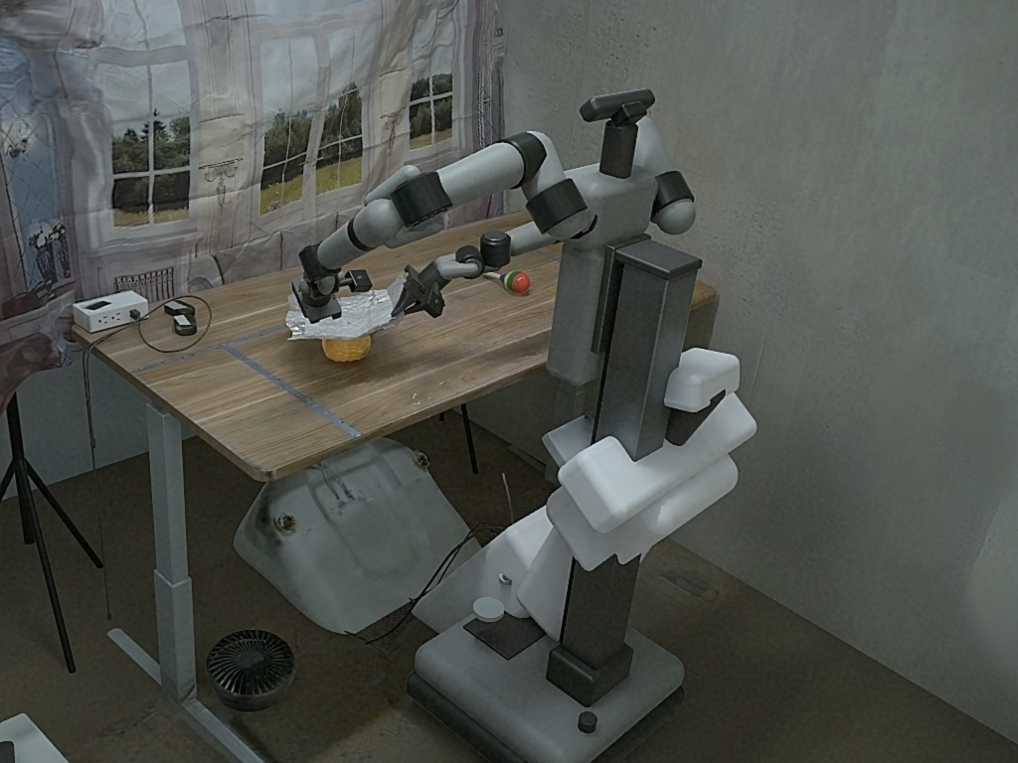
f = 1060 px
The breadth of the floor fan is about 0.21 m.
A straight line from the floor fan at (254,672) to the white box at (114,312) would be 0.89 m long.
